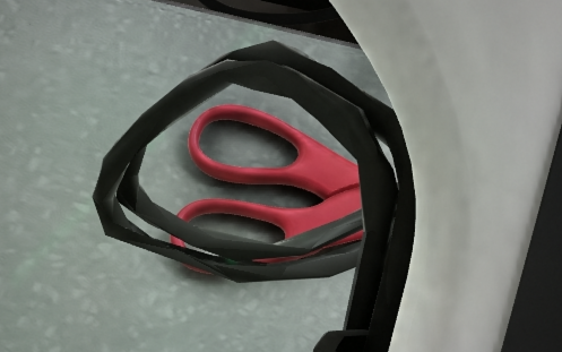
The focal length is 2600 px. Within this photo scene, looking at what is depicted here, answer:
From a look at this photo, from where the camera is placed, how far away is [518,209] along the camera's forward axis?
0.414 meters

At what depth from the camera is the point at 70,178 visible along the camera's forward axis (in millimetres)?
1026

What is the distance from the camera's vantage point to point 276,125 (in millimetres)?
1021

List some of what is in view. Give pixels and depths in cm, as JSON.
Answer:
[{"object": "red scissors", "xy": [335, 174], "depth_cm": 101.1}]

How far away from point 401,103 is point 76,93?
63.0cm

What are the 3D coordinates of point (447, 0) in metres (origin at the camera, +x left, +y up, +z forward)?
(-0.026, 0.027, 0.405)

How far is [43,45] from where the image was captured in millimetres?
1048

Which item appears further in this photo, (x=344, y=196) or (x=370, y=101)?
(x=344, y=196)

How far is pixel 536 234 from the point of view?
41.4cm

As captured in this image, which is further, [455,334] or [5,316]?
[5,316]

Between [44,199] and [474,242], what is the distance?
2.028ft

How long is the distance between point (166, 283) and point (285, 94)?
1.700ft

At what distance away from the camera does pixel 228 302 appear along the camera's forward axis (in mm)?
1003

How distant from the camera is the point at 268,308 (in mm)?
1002

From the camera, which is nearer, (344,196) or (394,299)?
(394,299)

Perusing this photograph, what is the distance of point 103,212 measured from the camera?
56.5 cm

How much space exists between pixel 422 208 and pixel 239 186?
0.599 m

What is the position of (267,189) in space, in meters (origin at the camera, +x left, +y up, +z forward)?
(0.005, -0.005, 1.021)
